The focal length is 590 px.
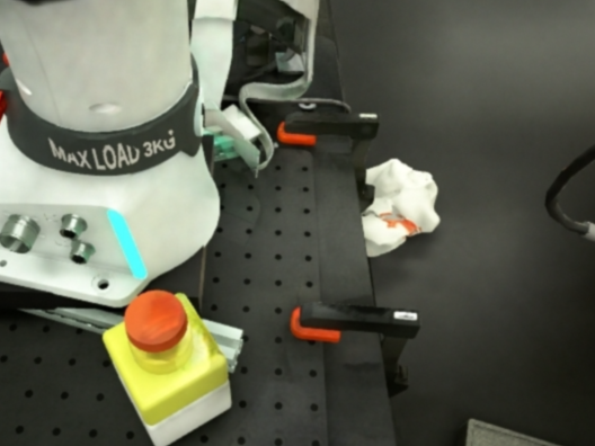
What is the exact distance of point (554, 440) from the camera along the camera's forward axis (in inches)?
24.05

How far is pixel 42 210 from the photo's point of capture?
38.6 cm

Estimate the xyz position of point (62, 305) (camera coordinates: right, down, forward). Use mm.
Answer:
(-180, 63, 443)

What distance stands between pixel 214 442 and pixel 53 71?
0.899 feet

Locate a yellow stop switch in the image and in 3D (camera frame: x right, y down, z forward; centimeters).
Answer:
(178, 353), at (-7.3, 8.0, 36.0)

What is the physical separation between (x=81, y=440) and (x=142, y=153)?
0.214 meters

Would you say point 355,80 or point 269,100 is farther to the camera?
point 355,80

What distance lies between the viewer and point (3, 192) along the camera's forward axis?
383 millimetres

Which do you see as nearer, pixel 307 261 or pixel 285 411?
pixel 285 411

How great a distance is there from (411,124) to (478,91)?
13.6 centimetres

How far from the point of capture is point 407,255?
28.69 inches

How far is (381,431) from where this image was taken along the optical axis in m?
0.450

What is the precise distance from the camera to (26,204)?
384 millimetres

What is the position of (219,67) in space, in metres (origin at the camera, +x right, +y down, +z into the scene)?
(-0.071, -0.141, 0.526)

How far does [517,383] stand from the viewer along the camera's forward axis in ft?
2.110

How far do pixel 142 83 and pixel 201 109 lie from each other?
68 millimetres

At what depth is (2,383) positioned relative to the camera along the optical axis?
0.433 metres

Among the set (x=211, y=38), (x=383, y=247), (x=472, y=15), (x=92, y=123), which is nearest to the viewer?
(x=92, y=123)
